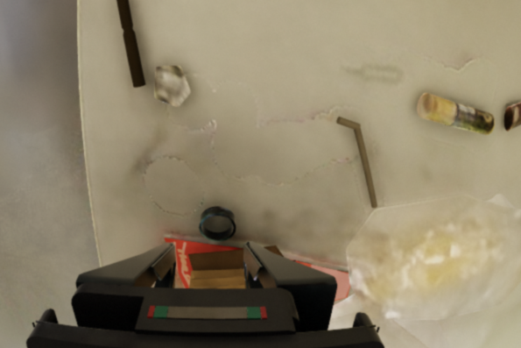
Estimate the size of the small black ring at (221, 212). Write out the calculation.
True span ≈ 2.1 cm
Edge pixels: (199, 223), (235, 223)
Span in pixels = 235 - 199 = 36 px
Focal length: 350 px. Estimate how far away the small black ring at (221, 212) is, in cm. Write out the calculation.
Distance = focal length * true span / span in pixels = 350 * 2.1 / 36 = 20.4 cm
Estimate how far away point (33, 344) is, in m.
0.08
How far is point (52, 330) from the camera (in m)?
0.08
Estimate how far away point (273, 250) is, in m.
0.20
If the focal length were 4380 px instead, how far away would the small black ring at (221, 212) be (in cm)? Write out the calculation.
Distance = focal length * true span / span in pixels = 4380 * 2.1 / 36 = 255.5 cm
